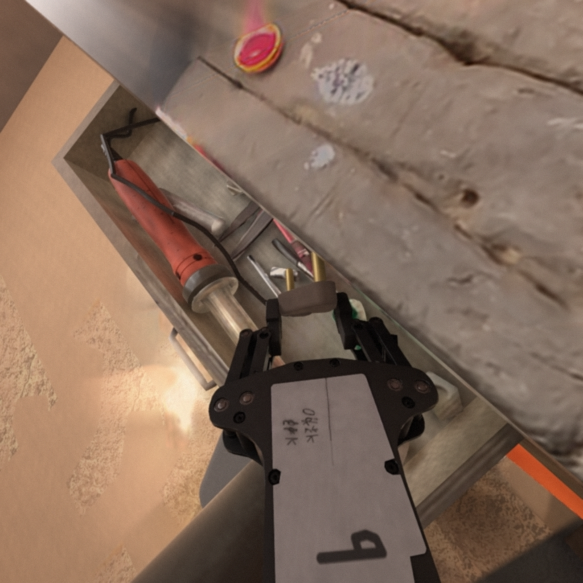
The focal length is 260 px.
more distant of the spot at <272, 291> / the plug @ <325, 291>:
spot at <272, 291>
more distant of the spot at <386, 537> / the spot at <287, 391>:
spot at <287, 391>
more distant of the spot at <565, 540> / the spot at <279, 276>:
spot at <565, 540>
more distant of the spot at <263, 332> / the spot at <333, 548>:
spot at <263, 332>
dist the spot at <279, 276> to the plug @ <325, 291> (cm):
9
